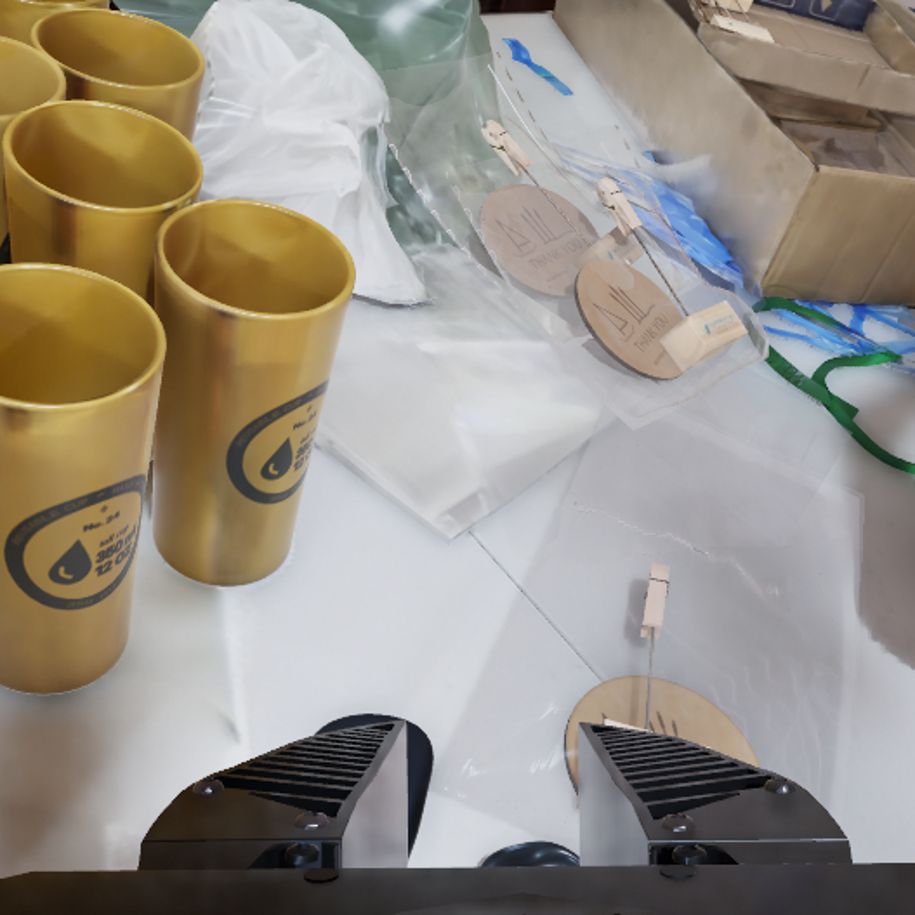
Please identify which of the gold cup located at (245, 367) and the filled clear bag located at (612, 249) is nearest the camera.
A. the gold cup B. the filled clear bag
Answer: A
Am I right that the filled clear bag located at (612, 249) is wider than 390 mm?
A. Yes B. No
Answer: B
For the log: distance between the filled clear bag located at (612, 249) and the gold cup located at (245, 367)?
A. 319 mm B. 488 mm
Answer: A
